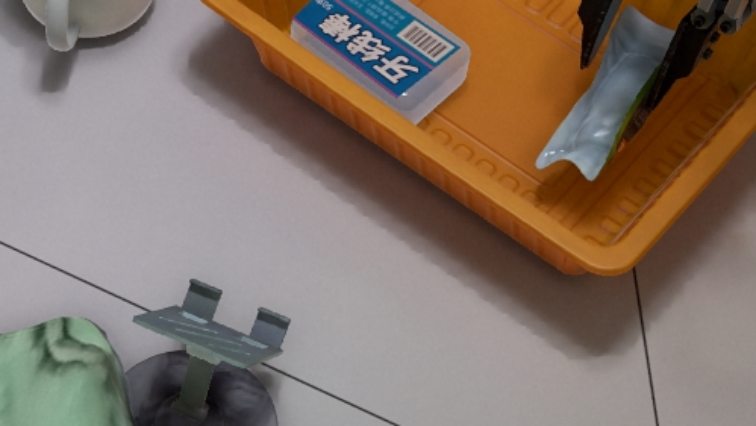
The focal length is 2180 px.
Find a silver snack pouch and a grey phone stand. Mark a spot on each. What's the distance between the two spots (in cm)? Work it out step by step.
Silver snack pouch: pixel (585, 147), depth ≈ 105.8 cm
Grey phone stand: pixel (187, 408), depth ≈ 100.5 cm
Difference across the image ≈ 22.8 cm
Depth difference = 105.8 − 100.5 = 5.3 cm
Total distance = √(difference across the image² + depth difference²) = √(22.8² + 5.3²) = 23.4 cm
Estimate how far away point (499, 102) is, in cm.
111.5
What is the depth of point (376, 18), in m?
1.10
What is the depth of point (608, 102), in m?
1.06
